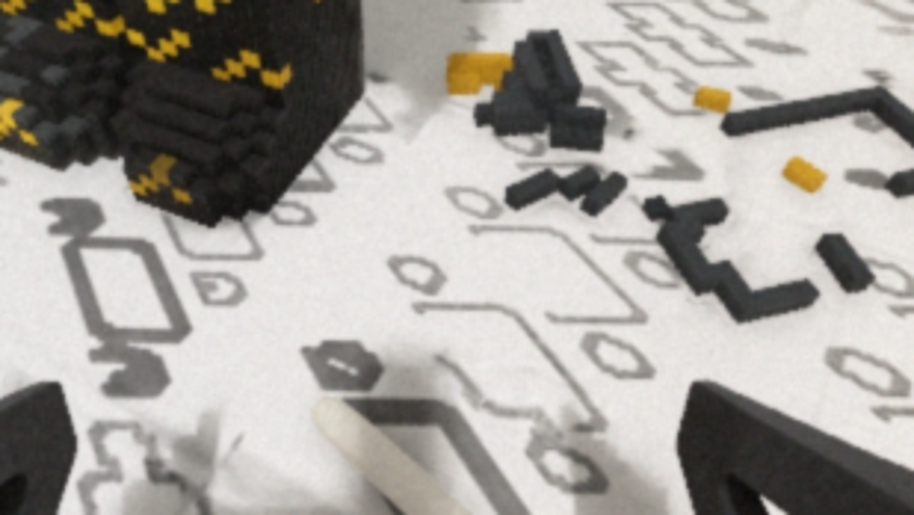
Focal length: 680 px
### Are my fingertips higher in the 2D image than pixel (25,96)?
no

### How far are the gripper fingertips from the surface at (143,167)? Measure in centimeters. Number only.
17

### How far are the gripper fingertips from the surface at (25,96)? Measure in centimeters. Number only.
23

